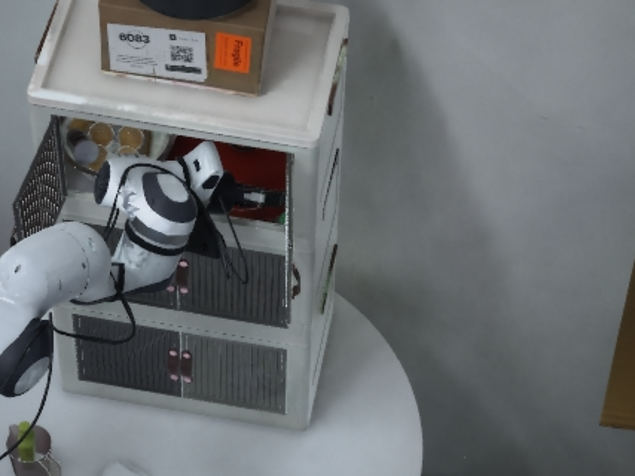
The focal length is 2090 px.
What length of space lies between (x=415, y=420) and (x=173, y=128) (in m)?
0.90

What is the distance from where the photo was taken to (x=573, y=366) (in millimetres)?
4107

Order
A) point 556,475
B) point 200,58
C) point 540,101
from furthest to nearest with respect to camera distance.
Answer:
point 556,475, point 540,101, point 200,58

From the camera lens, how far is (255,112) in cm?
328.5

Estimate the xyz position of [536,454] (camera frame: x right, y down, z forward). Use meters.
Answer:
(0.457, 0.453, 4.372)

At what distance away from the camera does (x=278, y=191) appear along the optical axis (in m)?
3.45

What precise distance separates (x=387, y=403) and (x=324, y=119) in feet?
2.70

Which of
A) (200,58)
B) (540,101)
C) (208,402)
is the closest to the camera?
(200,58)

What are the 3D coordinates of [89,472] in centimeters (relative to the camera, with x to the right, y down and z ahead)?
(-41.4, 42.6, 380.4)

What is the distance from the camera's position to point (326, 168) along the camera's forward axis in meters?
3.47

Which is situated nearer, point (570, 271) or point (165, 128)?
point (165, 128)

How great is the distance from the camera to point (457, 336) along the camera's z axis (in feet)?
13.62

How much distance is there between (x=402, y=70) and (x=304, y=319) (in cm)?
46.3

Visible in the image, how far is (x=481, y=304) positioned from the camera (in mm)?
4051

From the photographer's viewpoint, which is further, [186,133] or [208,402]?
[208,402]

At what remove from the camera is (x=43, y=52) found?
3332mm

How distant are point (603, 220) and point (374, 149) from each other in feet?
1.42

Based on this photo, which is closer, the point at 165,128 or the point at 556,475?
the point at 165,128

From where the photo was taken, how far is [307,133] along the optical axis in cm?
324.4

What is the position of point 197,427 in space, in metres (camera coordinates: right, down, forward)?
(-0.223, 0.351, 3.872)

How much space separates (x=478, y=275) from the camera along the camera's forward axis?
3.99 metres

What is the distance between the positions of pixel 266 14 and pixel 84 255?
492mm

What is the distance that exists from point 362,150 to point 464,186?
0.20 metres
